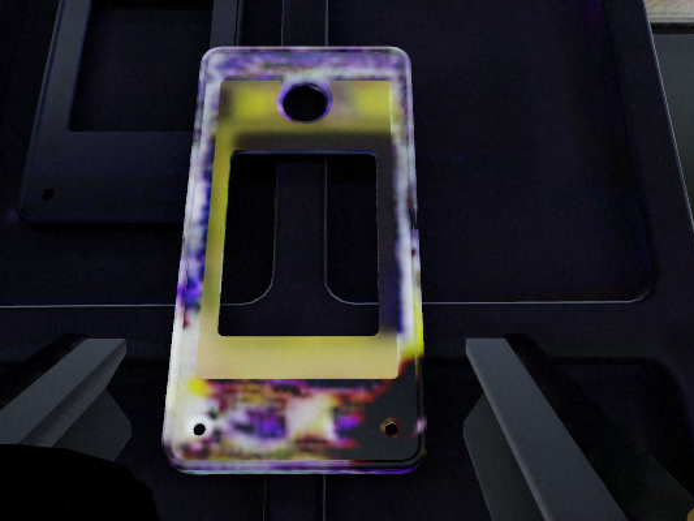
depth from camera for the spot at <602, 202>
189 mm
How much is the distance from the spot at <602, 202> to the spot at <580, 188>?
7 mm
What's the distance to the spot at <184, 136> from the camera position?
191 mm
